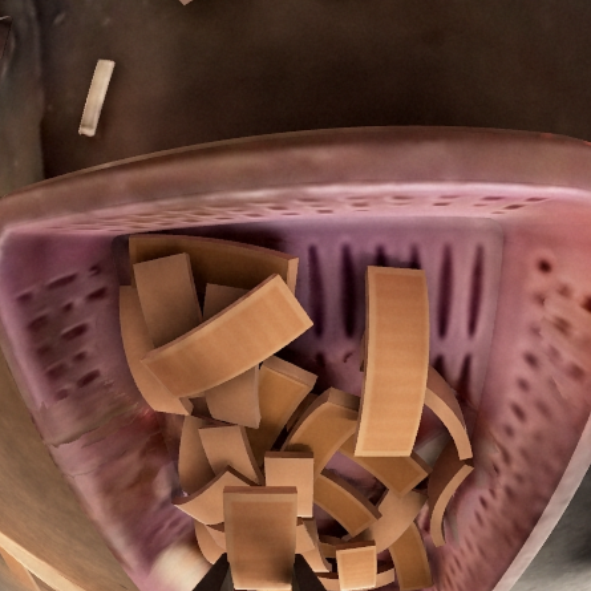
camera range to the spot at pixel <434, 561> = 18.7 cm.
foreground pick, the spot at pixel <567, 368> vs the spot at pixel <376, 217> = The spot at pixel <567, 368>.
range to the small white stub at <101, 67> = 12.0 cm.
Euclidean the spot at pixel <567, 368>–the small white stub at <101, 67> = 19.4 cm.
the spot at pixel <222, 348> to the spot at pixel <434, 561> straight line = 19.4 cm.
